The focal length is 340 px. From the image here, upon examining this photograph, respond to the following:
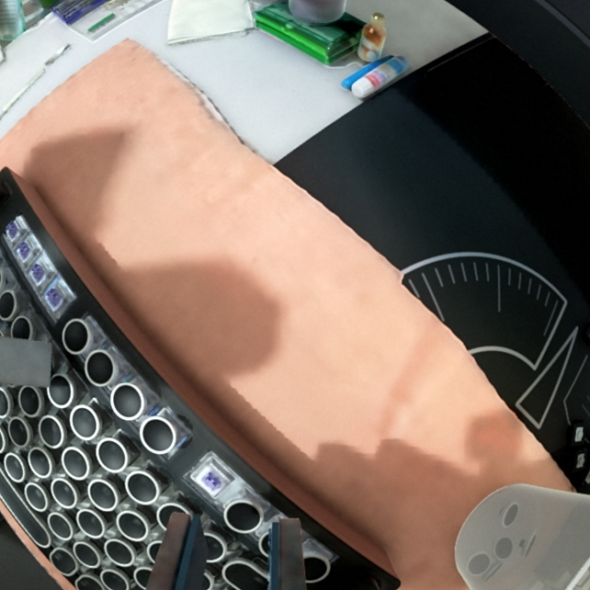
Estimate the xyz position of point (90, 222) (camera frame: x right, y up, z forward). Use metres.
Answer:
(-0.123, 0.044, 0.178)

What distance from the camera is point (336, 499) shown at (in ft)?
0.50

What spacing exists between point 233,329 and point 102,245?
9.3 centimetres

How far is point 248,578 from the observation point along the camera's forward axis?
112 millimetres

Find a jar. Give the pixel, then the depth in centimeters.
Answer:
(322, 3), 18.3 centimeters

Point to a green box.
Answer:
(287, 26)

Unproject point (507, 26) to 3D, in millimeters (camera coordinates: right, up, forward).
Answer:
(57, 71, 58)

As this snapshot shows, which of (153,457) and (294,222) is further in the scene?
(294,222)

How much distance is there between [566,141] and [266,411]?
0.31m

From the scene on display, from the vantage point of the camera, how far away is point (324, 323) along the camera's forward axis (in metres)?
0.17

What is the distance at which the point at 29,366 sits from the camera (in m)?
0.11

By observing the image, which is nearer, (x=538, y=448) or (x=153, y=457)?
(x=153, y=457)

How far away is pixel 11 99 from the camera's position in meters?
0.20

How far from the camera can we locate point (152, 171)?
186 millimetres

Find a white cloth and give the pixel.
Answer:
(195,17)

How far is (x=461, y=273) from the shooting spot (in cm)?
18.3

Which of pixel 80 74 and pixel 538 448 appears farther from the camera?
pixel 80 74

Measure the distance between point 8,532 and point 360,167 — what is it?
30.04 inches

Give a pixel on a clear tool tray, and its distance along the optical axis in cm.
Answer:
[88, 27], 22.7 cm

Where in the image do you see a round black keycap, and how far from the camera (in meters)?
[238, 516], 0.118 meters

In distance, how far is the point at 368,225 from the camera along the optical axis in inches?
7.33

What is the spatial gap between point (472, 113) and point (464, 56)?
7.0cm
